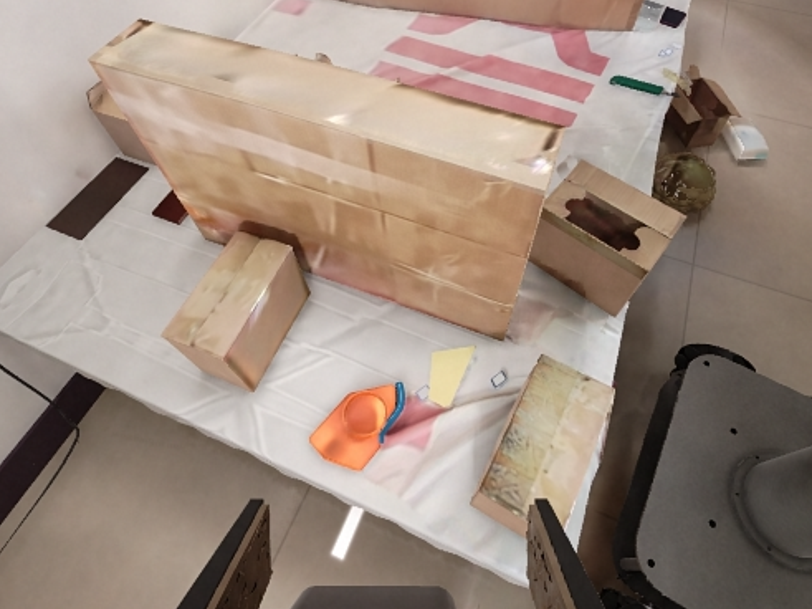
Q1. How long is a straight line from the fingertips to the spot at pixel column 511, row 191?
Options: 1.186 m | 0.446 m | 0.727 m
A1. 0.446 m

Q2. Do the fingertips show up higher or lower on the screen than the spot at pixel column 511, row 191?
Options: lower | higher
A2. lower

